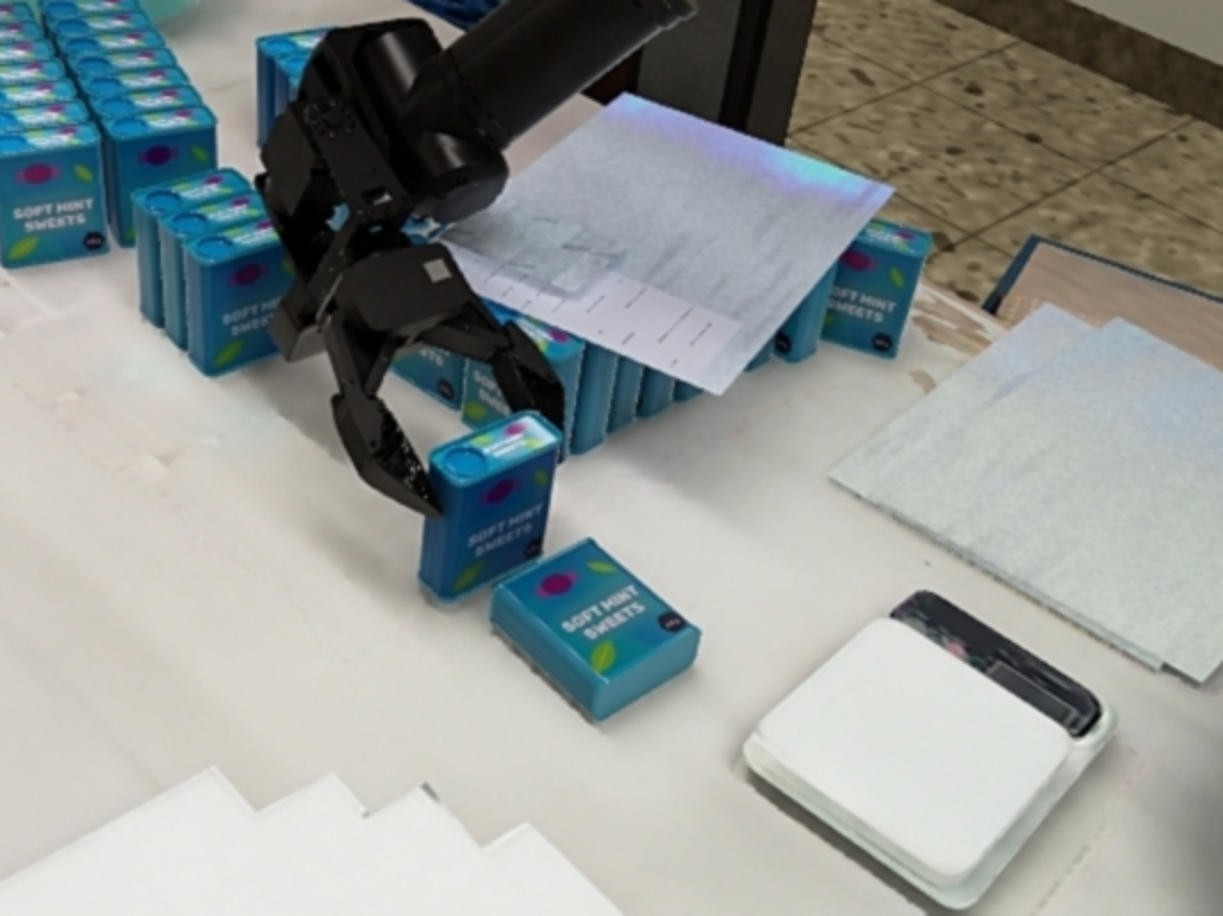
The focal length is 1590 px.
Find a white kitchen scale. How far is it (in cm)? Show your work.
Pixel: (907, 705)
Opposite edges: (826, 661), (1043, 817)
Size in pixels = sqrt((1043 - 826)^2 + (817 - 661)^2) = 267 px
Actual size: about 15.0 cm
Depth = focal length * actual size / size in pixels = 1590 * 15.0 / 267 = 89.3 cm
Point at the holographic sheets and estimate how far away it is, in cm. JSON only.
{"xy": [1182, 559], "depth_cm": 111.1}
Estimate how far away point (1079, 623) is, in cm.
105.3
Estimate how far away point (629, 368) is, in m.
1.125
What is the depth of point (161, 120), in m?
1.233
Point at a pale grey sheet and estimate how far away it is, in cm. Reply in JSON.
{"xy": [877, 469], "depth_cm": 115.4}
